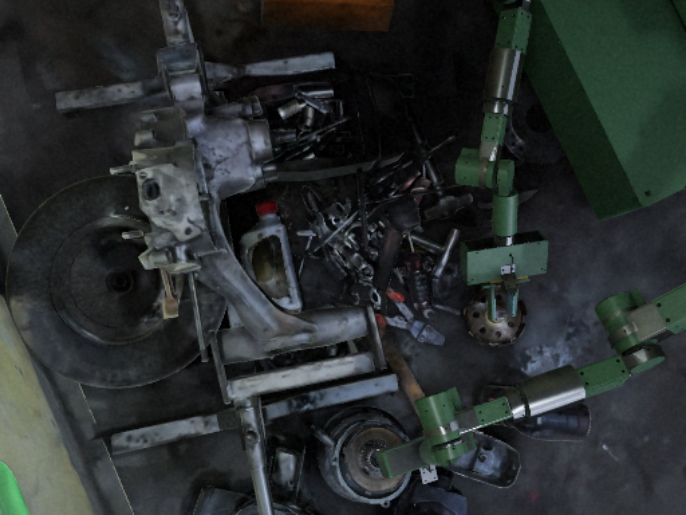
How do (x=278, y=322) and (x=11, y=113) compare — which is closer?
(x=278, y=322)

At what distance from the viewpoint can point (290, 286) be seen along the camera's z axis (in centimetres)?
153.6

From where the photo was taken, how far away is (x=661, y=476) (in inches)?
64.71

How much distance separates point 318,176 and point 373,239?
16.8cm

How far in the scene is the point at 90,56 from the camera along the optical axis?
160.6cm

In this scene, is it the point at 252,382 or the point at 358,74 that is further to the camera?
the point at 358,74

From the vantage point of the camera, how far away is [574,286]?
1661 millimetres

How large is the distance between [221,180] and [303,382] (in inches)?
12.55

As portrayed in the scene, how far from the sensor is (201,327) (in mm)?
1093

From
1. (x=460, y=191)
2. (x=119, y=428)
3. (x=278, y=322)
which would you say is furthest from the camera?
(x=460, y=191)

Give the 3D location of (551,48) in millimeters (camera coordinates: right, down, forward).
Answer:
(385, -385, 1484)

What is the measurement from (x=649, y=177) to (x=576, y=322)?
14.19 inches

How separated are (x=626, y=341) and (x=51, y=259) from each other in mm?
995

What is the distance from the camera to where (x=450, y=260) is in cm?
164.1

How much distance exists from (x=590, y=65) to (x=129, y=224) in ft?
2.909

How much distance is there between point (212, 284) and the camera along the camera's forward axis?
1156 millimetres

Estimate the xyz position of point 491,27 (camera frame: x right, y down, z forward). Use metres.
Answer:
(0.313, -0.485, 1.694)

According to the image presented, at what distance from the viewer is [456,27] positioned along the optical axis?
5.534 ft

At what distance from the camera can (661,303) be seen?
1202mm

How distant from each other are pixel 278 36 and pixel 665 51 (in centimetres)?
74.7

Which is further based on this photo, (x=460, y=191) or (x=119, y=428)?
(x=460, y=191)

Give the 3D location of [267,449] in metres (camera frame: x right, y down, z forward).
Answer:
(-0.148, 0.376, 1.571)

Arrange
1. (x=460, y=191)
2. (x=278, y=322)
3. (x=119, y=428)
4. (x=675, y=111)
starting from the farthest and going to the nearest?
1. (x=460, y=191)
2. (x=119, y=428)
3. (x=675, y=111)
4. (x=278, y=322)
